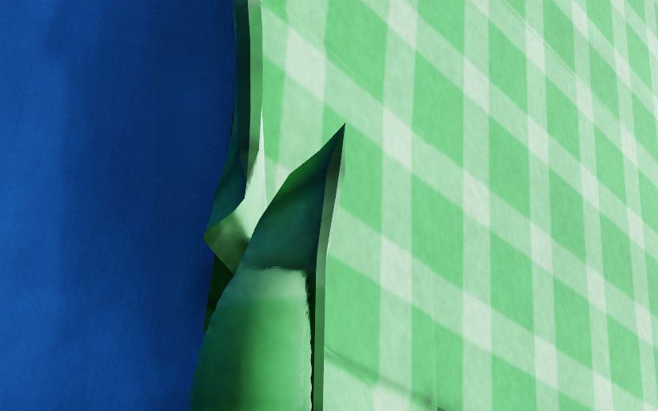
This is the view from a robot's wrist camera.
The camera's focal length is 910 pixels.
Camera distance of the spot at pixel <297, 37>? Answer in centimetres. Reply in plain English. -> About 22.5 cm.
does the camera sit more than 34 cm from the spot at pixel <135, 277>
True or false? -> false
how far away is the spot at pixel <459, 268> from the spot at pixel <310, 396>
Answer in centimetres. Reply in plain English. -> Roughly 14.6 cm in a straight line.
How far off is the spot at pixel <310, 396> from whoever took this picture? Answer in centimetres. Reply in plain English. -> It's 12.0 cm away.
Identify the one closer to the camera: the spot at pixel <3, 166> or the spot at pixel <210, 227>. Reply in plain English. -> I'd say the spot at pixel <210, 227>.
